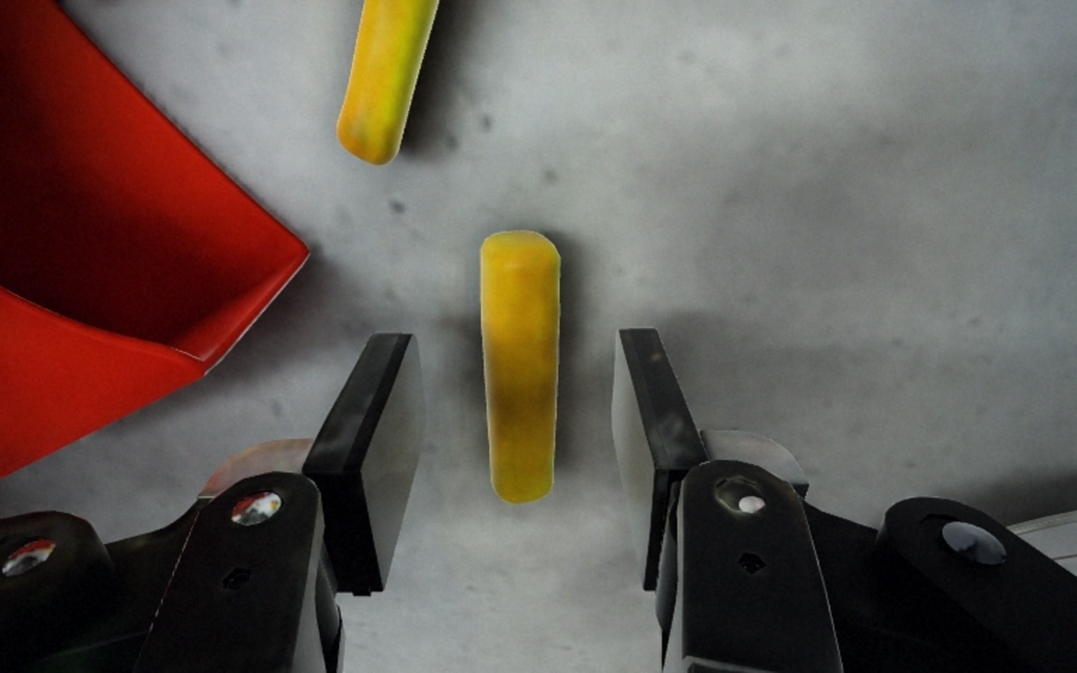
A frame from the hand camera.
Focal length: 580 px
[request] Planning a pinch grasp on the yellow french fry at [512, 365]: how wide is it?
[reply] 1.4 centimetres.
